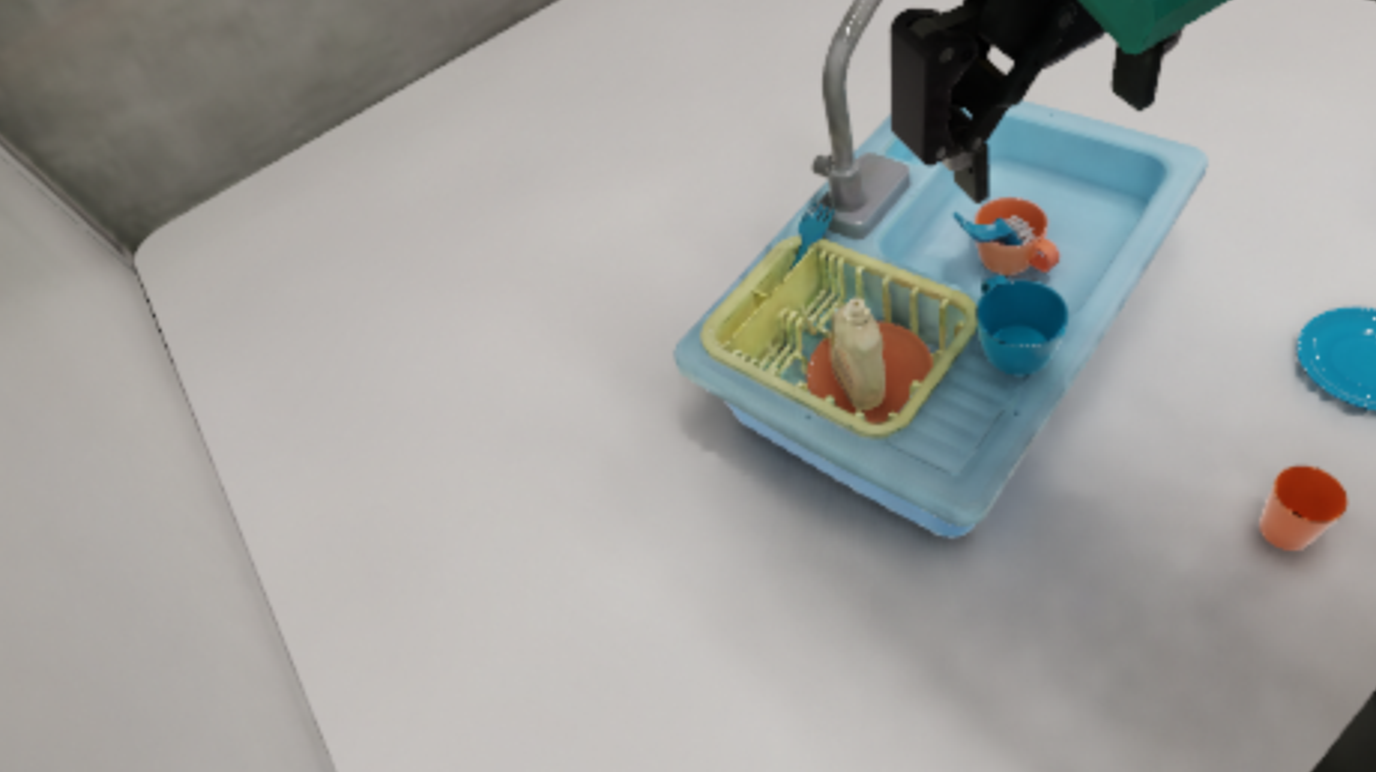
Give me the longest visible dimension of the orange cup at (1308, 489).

Around 2.4in, longest side.

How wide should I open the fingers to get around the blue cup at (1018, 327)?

roughly 2.2in

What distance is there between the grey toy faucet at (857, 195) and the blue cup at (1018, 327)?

Best guess: 6.7in.

